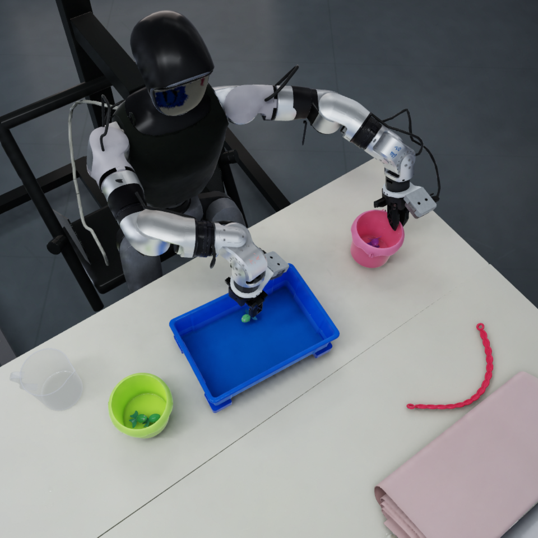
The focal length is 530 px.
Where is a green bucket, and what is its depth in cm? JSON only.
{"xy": [156, 397], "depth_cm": 108.2}
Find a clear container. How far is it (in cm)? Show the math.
Location: (64, 392)
Edges: (26, 358), (78, 400)
Span in the image = sqrt((78 - 26)**2 + (400 - 358)**2) = 67 px
Real span ~ 13.8 cm
Depth = focal length * real span / span in the image = 530 * 13.8 / 67 = 109.2 cm
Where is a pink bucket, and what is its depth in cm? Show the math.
Location: (369, 227)
Edges: (354, 219), (391, 254)
Span in the image = sqrt((391 - 354)**2 + (254 - 219)**2) = 51 px
Real span ~ 11.4 cm
Depth = focal length * real span / span in the image = 530 * 11.4 / 51 = 118.5 cm
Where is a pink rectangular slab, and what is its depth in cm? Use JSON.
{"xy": [486, 460], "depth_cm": 98.6}
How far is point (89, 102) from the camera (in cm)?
127.5
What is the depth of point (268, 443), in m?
1.042
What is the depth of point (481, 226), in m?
2.240
